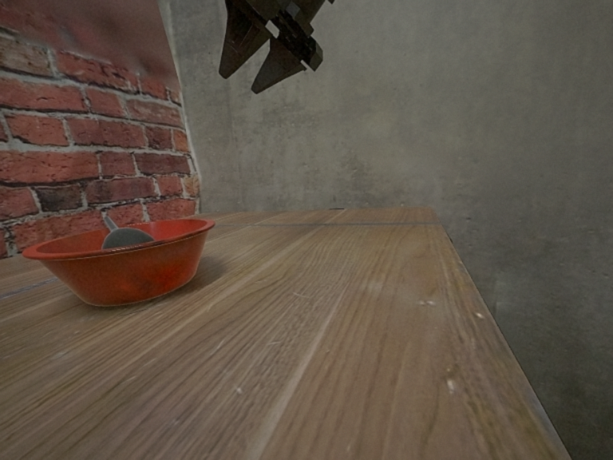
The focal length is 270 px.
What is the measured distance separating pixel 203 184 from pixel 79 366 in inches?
32.95

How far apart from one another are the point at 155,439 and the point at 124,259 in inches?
5.83

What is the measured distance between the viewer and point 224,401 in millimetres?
133

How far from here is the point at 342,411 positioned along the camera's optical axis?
0.12 meters

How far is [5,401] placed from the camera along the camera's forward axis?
14.4 cm

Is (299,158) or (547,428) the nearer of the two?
(547,428)

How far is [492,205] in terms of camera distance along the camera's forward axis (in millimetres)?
656

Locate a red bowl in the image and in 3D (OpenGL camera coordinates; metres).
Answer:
[99,277], at (-0.171, -0.039, -0.221)

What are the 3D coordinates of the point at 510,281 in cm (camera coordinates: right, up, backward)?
(51.3, -12.9, -67.5)

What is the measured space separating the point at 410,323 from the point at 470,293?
0.07 meters

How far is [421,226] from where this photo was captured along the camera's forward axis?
473 millimetres

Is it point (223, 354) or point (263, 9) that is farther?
point (263, 9)

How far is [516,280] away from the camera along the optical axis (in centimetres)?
67.1

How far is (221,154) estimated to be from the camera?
34.98 inches

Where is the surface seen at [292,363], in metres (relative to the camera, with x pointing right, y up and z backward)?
(-0.008, -0.077, -0.155)

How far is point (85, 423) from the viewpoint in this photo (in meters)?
0.13

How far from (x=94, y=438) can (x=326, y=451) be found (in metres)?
0.10

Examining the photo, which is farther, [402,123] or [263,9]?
[402,123]
